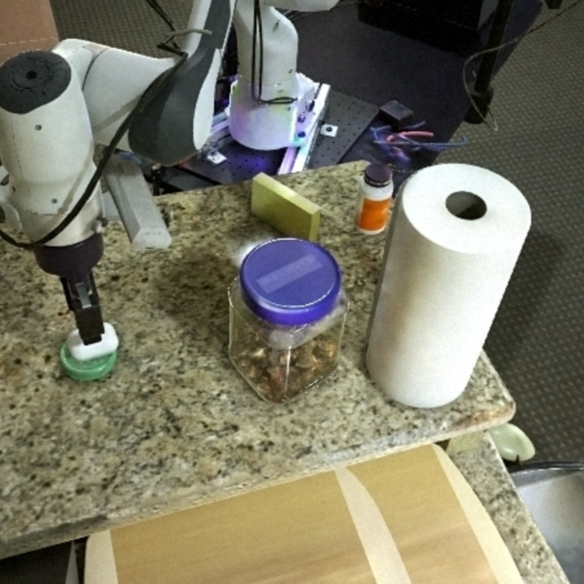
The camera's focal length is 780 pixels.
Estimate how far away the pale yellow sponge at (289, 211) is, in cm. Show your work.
True size ≈ 11.8 cm
Edge pixels: (251, 189), (318, 229)
Size in pixels = √((318 - 251)² + (229 - 189)²) = 78 px
Distance from the camera = focal length × true size / size in pixels = 780 × 11.8 / 78 = 118.0 cm
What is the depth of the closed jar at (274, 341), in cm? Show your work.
True size ≈ 13.6 cm
Edge pixels: (229, 337), (340, 348)
Size in pixels = √((340 - 229)² + (348 - 337)²) = 112 px
Distance from the camera = focal length × true size / size in pixels = 780 × 13.6 / 112 = 94.7 cm
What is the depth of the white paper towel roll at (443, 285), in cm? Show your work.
True size ≈ 14.3 cm
Edge pixels: (381, 261), (497, 307)
Size in pixels = √((497 - 381)² + (307 - 261)²) = 125 px
Distance from the camera = focal length × true size / size in pixels = 780 × 14.3 / 125 = 89.2 cm
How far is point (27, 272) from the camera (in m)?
1.09
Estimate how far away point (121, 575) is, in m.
0.91
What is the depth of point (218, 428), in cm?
94.3
